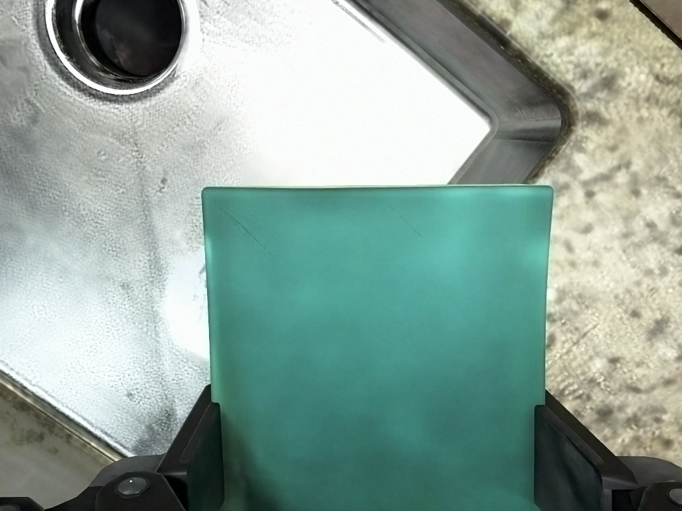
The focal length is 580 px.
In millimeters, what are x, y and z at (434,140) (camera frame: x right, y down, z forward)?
(66, -82, 413)

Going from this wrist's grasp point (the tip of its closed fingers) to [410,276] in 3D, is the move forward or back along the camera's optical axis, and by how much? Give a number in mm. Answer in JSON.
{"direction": "back", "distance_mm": 28}

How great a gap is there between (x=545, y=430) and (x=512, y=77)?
0.762ft

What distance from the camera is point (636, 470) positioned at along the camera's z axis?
0.355 ft

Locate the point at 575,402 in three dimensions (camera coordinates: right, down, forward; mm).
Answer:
(117, 73, 289)

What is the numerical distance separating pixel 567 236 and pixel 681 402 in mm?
104

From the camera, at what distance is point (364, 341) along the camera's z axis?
0.123m

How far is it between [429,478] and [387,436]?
1.3 centimetres

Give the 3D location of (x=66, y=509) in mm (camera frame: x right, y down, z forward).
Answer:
(-46, 43, 98)

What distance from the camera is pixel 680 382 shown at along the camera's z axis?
0.941 ft

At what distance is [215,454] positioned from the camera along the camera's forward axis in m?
0.122

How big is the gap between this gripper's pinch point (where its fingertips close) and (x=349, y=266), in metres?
0.047

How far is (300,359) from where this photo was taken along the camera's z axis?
0.408ft

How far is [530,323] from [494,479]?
35 millimetres

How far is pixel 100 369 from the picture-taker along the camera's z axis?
1.476 ft

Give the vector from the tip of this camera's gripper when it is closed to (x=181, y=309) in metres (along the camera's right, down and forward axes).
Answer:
(-0.129, 0.002, 0.292)

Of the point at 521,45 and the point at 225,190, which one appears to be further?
the point at 521,45

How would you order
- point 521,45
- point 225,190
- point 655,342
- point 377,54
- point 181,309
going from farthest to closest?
point 181,309, point 377,54, point 655,342, point 521,45, point 225,190

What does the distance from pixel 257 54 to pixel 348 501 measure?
34.4cm

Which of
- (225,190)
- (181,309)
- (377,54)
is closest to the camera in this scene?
(225,190)

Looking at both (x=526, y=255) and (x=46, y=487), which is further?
(x=46, y=487)

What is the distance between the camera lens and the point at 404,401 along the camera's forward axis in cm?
12.5

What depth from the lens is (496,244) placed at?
12.3cm

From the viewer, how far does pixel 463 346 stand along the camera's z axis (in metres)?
0.125

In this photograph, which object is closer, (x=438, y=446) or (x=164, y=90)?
(x=438, y=446)

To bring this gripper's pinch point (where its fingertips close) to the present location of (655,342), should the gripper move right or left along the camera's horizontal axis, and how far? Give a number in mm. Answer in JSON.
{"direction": "right", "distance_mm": 145}

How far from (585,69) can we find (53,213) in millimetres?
367
